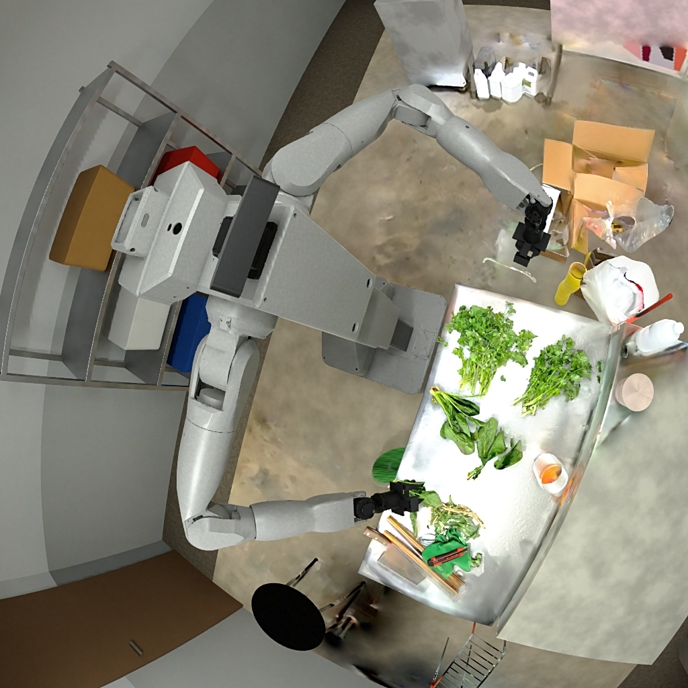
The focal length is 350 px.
(1) What's the distance to the brown box at (x=81, y=224) from the camera position?
Solution: Approximately 120.4 cm.
(2) Is the white plastic bag at (x=631, y=287) farther from the camera than the cleaver at (x=408, y=571), or is it the other way around?
Solution: The cleaver is farther.
(3) Is the distance from the camera to point (x=375, y=476) smaller than the distance from the camera to the spinach plant at (x=490, y=445)? (Y/N)
Solution: N
(4) How far is point (x=490, y=441) from me, looking through this camera?
Solution: Looks like 105.7 cm.
(5) I'd like the distance from the camera to point (x=132, y=183).
Solution: It's about 143.8 cm away.
(6) Please tell me the depth of point (x=476, y=383) as seen from the camera.
Solution: Depth: 109.2 cm.
(7) Tell me the distance between the camera and point (x=229, y=464).
Solution: Somewhere near 234.3 cm.
(8) Compute the norm of the vector from the cleaver at (x=408, y=571) to the spinach plant at (x=490, y=445).
Solution: 58.3 cm
